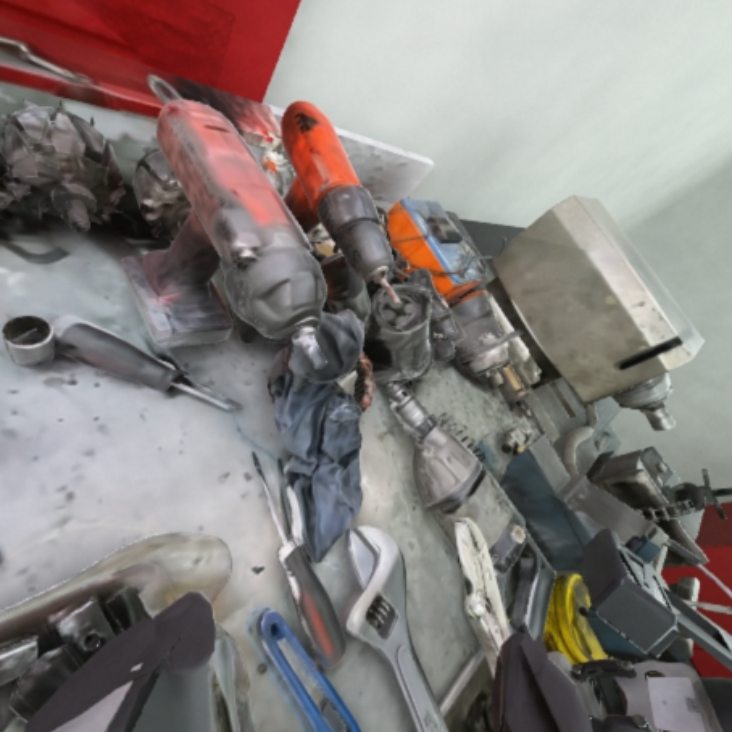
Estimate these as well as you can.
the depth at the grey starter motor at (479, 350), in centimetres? Looks like 58.2 cm.
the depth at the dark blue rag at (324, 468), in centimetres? Looks like 40.5 cm.
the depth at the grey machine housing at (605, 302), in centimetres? Looks like 58.7 cm.
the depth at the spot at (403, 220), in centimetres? Looks like 62.1 cm.
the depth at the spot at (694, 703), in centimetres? Looks like 23.1 cm.
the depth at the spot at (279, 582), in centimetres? Looks like 34.6 cm.
